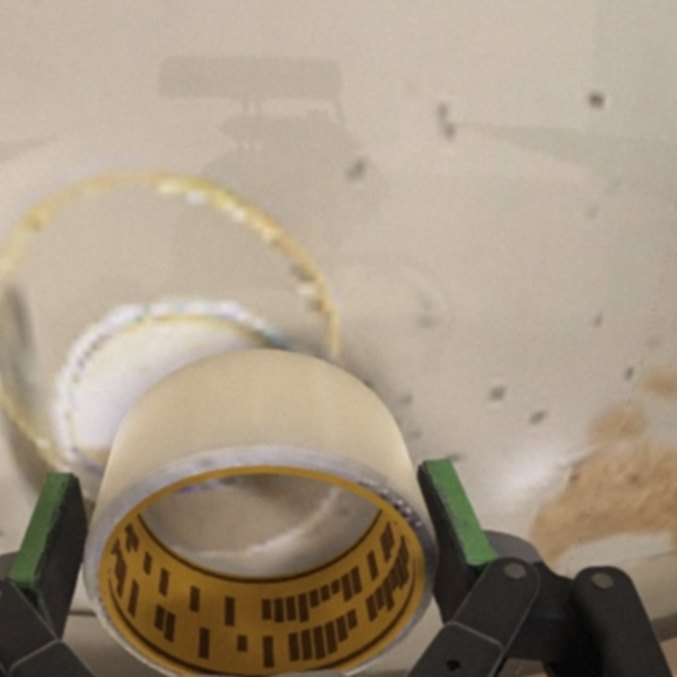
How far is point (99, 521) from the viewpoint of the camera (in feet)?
0.372

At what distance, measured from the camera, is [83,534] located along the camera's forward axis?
138 millimetres

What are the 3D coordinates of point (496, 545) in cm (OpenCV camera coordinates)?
(3.6, 4.5, 12.3)

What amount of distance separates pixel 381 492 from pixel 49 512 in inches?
2.96

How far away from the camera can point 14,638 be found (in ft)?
0.278

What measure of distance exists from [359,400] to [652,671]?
0.089m

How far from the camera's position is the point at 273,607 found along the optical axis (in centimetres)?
17.1

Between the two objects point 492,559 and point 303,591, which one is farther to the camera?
point 303,591

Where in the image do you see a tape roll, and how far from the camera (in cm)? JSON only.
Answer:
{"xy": [297, 429], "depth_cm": 11.7}

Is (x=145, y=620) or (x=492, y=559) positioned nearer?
(x=492, y=559)

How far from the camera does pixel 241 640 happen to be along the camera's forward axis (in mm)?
158

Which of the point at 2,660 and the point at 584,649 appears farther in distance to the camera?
the point at 584,649

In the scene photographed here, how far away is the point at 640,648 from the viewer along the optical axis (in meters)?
0.089

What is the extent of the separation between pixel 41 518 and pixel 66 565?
0.042 feet

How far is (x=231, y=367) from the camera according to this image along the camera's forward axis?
0.136 meters

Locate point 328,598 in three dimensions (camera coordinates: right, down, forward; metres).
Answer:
(-0.002, 0.079, 0.169)

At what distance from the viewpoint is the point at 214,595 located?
0.170m

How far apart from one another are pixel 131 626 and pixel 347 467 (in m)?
0.074
